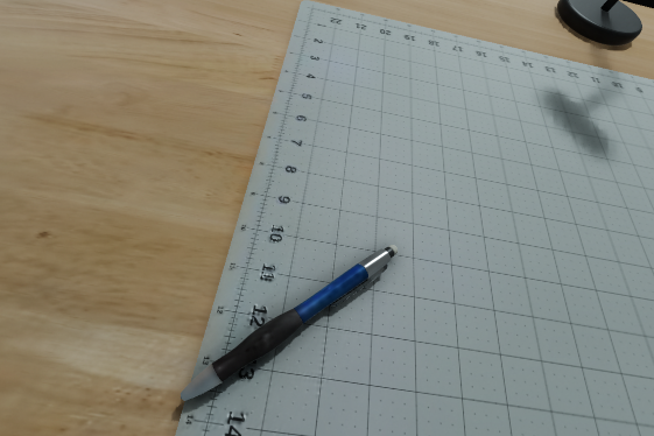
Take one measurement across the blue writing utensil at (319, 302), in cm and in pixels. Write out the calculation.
True span ~ 13.4 cm
Edges: (180, 395), (397, 251)
Span in pixels = sqrt((397 - 180)**2 + (395 - 251)**2) = 260 px
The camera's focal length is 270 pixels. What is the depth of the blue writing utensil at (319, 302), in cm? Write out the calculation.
Distance = focal length * true span / span in pixels = 270 * 13.4 / 260 = 13.9 cm
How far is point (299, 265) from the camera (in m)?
0.159
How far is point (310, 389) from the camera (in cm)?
13.4
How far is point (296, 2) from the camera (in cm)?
27.2
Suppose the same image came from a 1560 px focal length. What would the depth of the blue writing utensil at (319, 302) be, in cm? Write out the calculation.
Distance = focal length * true span / span in pixels = 1560 * 13.4 / 260 = 80.4 cm
